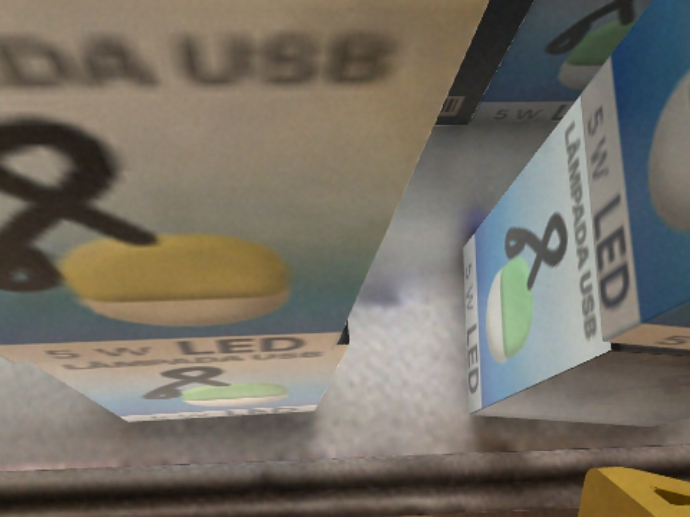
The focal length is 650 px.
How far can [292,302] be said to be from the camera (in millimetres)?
92

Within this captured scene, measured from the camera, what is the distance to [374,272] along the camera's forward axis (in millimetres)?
232

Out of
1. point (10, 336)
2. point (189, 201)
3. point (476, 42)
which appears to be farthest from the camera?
point (476, 42)

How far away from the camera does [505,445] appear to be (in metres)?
0.22

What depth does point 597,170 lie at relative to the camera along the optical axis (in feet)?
0.45

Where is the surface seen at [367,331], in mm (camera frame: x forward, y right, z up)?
(224, 7, -25)

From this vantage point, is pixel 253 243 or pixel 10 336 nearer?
pixel 253 243

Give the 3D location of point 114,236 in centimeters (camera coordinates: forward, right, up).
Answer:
(6.6, -2.4, 0.2)

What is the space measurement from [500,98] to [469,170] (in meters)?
0.03

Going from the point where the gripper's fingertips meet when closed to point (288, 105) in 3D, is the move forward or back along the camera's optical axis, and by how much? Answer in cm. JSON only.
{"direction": "back", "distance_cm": 4.6}

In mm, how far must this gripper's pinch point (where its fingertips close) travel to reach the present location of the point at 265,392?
78

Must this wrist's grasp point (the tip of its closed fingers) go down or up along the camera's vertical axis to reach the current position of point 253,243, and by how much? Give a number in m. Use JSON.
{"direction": "up", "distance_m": 0.037}

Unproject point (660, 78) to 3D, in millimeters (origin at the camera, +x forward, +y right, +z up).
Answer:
(118, 55, 31)

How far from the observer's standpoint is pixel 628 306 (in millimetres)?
121

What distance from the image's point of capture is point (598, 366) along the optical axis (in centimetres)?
14.3

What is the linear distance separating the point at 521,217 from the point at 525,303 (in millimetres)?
24

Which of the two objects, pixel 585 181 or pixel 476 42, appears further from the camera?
pixel 476 42

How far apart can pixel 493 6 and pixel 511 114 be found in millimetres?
64

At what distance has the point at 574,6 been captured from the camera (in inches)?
7.91

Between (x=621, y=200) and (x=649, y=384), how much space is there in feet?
0.18

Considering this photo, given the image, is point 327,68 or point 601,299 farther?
point 601,299

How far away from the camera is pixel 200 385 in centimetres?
15.4

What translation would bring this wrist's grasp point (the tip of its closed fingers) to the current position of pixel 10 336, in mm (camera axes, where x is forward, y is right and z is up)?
(6, -42, 23)

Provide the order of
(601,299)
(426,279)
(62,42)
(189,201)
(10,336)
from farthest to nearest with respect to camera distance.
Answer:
(426,279), (601,299), (10,336), (189,201), (62,42)

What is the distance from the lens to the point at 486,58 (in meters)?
0.22

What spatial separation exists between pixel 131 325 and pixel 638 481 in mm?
74

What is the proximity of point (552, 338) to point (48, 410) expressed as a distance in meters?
0.15
